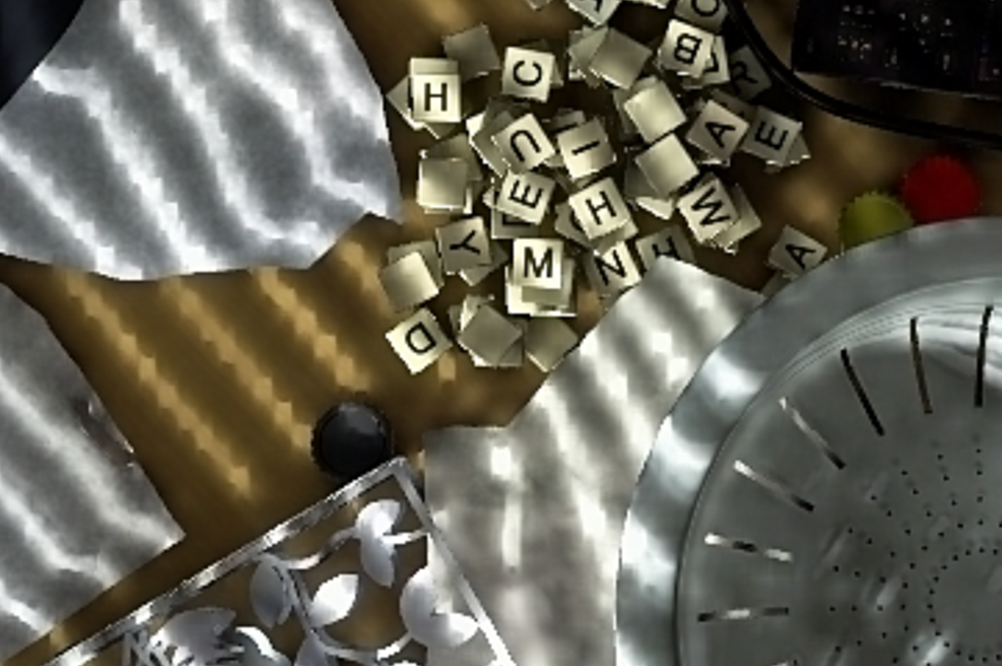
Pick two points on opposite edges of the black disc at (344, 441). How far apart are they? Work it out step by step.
Physical span ≈ 3.1 cm
Opposite edges: (314, 460), (385, 417)
Span in pixels = sqrt((385 - 314)^2 + (460 - 417)^2) = 83 px
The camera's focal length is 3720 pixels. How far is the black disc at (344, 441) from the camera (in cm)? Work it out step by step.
Distance from the camera = focal length * physical span / span in pixels = 3720 * 3.1 / 83 = 138.9 cm
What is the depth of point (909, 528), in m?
1.394
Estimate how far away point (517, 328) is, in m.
1.415
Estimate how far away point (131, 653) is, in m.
1.403
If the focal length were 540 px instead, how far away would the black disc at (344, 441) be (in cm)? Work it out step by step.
Distance from the camera = focal length * physical span / span in pixels = 540 * 3.1 / 83 = 20.2 cm
